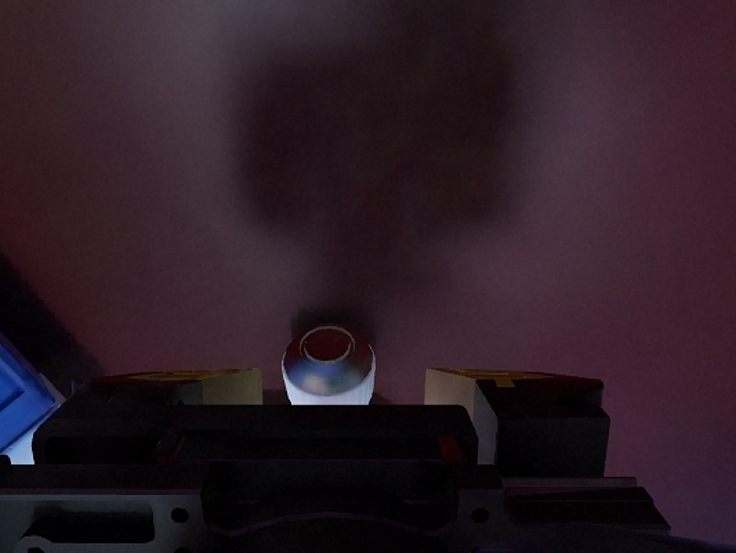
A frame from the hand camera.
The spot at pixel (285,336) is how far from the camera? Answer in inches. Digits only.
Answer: 10.5
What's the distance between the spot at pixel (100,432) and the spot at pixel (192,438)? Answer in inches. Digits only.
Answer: 0.6
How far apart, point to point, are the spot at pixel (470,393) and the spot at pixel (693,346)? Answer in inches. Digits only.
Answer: 7.2
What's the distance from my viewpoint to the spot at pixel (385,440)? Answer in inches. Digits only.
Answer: 3.5
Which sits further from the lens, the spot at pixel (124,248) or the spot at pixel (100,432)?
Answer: spot at pixel (124,248)
